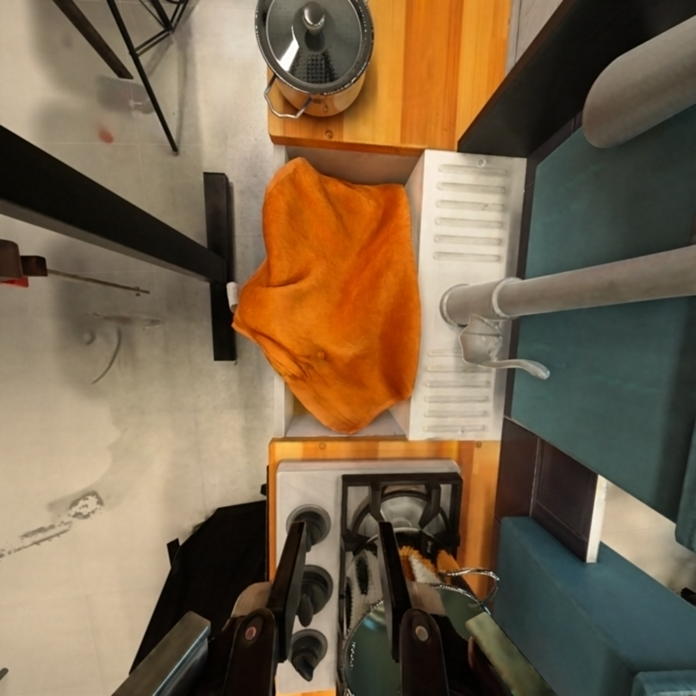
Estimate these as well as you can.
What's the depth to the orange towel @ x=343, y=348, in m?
I'd estimate 0.265 metres.

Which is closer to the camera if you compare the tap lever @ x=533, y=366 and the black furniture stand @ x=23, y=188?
Going with the tap lever.

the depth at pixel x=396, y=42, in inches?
The depth is 8.8 inches.

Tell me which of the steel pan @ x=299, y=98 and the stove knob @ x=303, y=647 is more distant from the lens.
The stove knob, it's more distant.

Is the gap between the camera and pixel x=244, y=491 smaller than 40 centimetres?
Nope

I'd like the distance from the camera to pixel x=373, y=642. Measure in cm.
It's 22.2 centimetres away.

